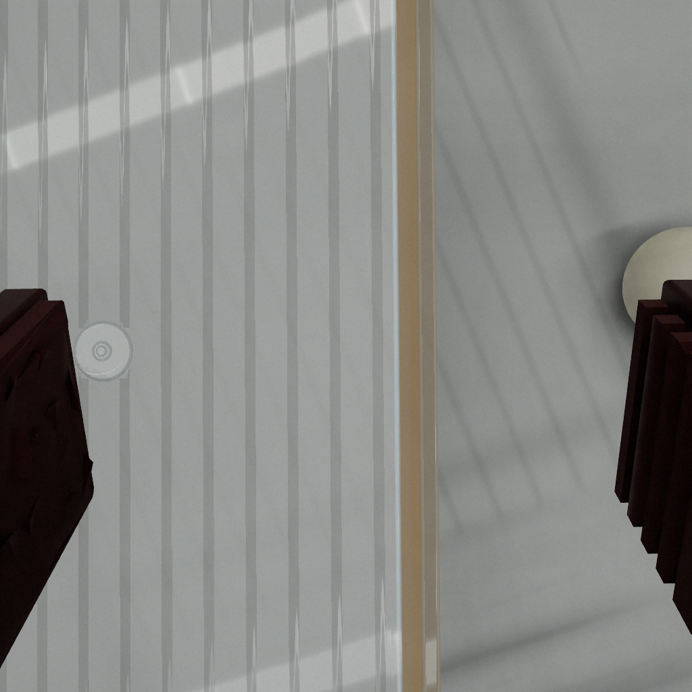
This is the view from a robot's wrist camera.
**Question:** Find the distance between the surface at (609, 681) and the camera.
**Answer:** Approximately 191 mm.

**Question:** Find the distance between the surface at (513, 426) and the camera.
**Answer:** Approximately 194 mm.

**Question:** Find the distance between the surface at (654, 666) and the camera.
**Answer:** Approximately 190 mm.

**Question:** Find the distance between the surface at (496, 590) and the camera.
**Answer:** Approximately 193 mm.

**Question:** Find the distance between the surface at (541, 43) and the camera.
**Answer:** Approximately 195 mm.

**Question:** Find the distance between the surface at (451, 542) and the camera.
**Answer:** Approximately 194 mm.

